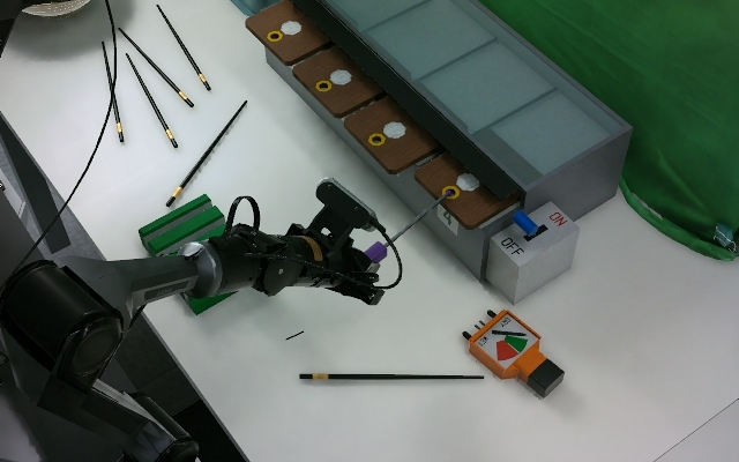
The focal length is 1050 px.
Prompt: Report the depth value at the chopstick near (397, 375). [metres]
Response: 1.34 m

Prompt: Report the depth value at the spot at pixel (403, 403). [metres]
Response: 1.32 m

Prompt: Report the depth value at the meter near (524, 358). [metres]
Response: 1.33 m

Prompt: Report the depth value at the spot at pixel (17, 144). [metres]
Response: 2.15 m

Prompt: Report the depth value at the spot at pixel (601, 211). [metres]
Response: 1.51 m

